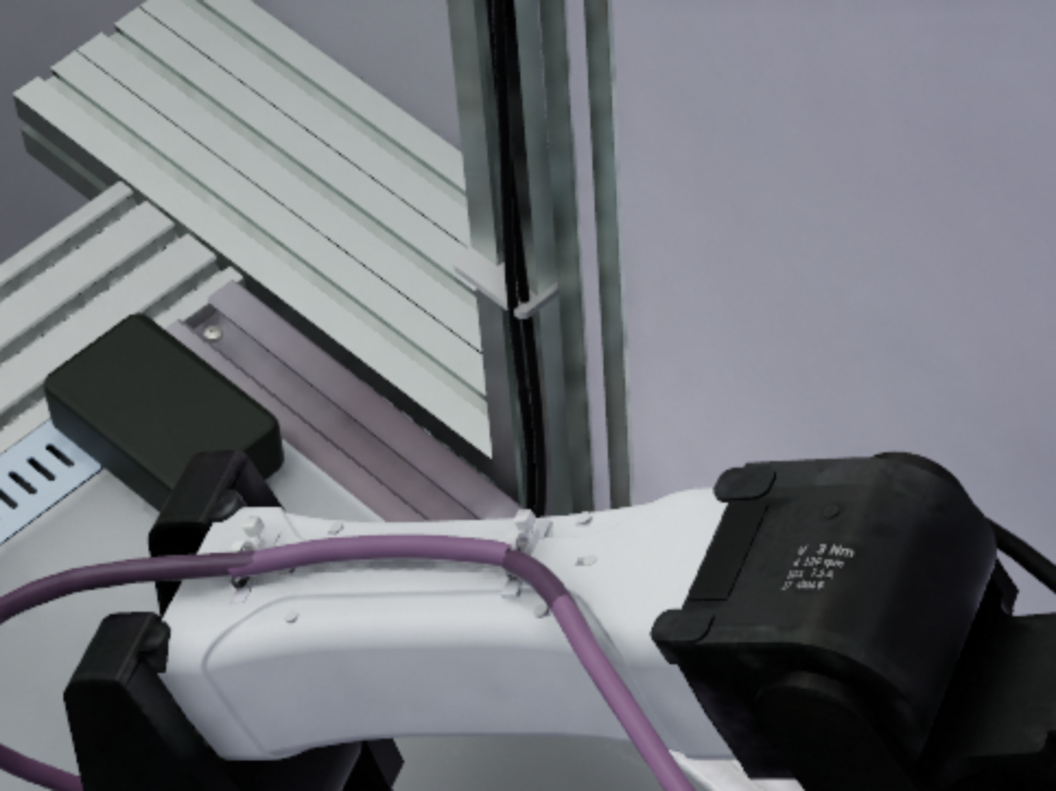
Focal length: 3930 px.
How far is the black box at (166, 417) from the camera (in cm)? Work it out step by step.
True size ≈ 6.6 cm
Edges: (118, 478), (209, 364)
Size in the image = √((209 − 118)² + (478 − 364)²) = 146 px
Depth = focal length × true size ÷ size in the image = 3930 × 6.6 ÷ 146 = 177.7 cm
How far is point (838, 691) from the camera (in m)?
1.027
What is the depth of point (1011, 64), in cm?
130.2
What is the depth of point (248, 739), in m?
1.154
